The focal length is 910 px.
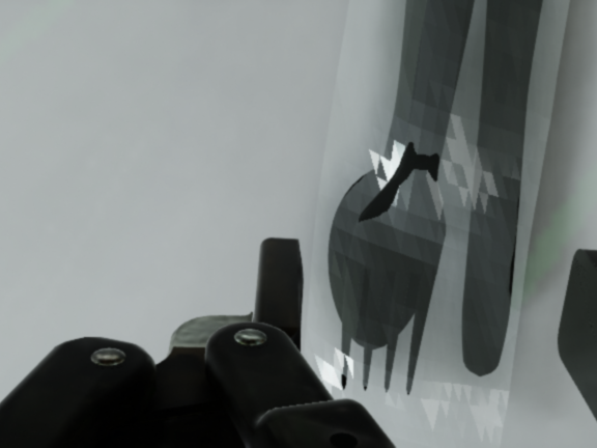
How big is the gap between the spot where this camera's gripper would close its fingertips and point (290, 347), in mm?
58

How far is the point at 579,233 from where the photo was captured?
0.801ft

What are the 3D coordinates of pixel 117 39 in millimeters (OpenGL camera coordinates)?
(-44, 45, -222)

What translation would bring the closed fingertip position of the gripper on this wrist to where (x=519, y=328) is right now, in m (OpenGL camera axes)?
(0.037, -0.017, -0.083)

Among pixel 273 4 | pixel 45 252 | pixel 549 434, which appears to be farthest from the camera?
pixel 549 434

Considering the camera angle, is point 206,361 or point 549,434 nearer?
point 206,361

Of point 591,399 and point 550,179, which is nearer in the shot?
point 591,399

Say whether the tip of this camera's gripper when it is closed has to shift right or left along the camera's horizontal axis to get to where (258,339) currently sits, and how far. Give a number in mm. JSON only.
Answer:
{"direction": "left", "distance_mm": 30}

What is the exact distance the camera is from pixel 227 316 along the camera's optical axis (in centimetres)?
13.8

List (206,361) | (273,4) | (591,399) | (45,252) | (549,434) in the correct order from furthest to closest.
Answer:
(549,434), (45,252), (273,4), (591,399), (206,361)

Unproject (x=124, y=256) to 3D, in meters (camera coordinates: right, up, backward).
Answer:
(-0.047, -0.009, -0.243)

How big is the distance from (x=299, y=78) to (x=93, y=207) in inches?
2.50

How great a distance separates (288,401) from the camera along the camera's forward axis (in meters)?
0.107

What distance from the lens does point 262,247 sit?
0.158 m

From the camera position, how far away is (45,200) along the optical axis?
0.237 m

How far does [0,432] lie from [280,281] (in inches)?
2.20

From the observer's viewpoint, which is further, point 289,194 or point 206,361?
point 289,194

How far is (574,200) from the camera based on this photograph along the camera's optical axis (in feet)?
0.790

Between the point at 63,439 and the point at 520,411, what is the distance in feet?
0.625

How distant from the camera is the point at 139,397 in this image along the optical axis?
4.38 inches

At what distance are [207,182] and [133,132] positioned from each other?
0.023m

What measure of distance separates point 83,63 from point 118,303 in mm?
66

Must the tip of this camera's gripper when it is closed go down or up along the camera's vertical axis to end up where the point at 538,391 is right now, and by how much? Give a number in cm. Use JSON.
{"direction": "down", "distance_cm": 3.6}

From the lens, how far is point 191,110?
229 mm

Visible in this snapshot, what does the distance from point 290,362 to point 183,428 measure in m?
0.016

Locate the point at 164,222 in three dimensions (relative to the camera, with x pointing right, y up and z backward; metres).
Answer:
(-0.035, 0.000, -0.240)

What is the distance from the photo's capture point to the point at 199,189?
23.7 centimetres
